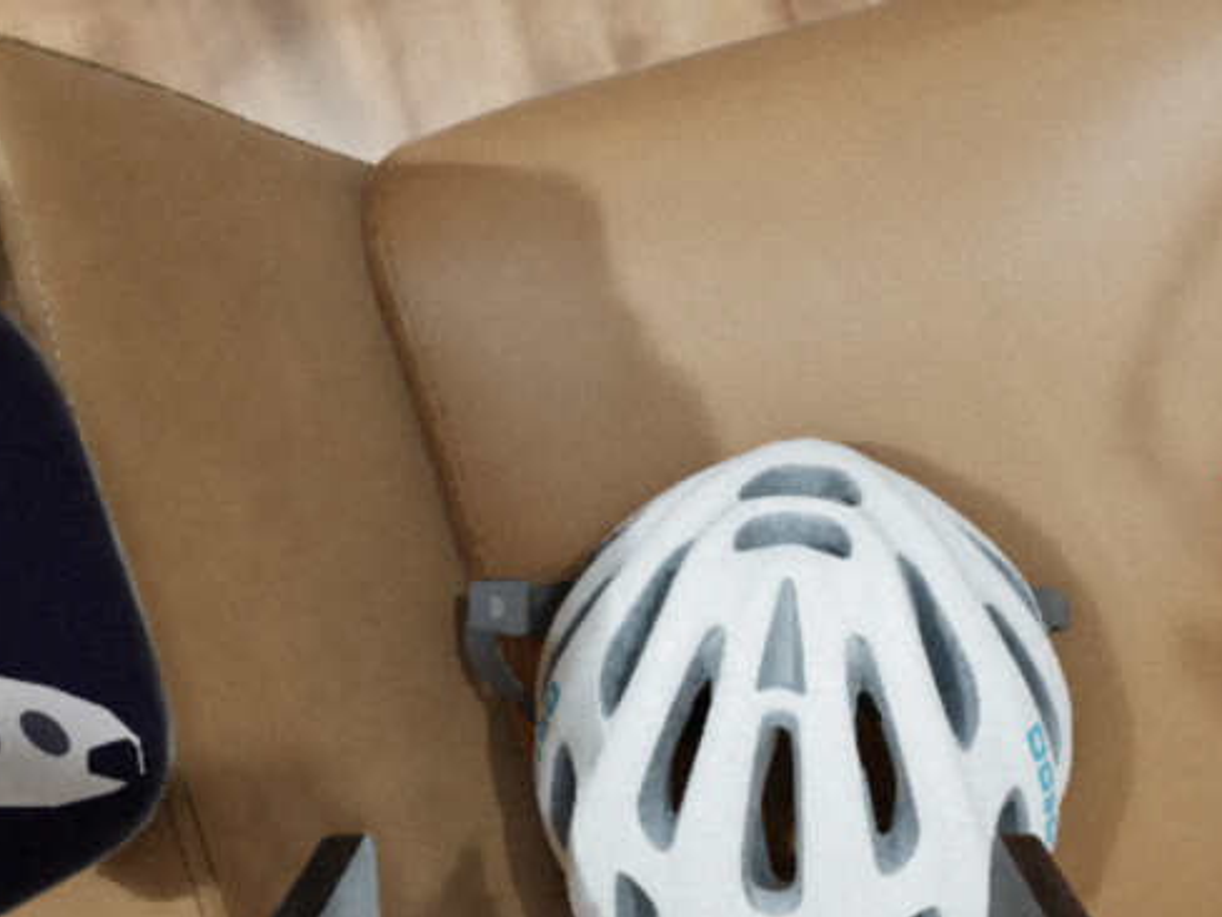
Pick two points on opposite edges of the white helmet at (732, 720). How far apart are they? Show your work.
True span ≈ 20.3 cm
Opposite edges: (528, 720), (1071, 720)
Span in pixels = 1071 − 528 = 543 px
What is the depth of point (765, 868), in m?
0.425
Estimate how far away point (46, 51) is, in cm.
32.0
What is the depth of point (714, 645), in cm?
40.1
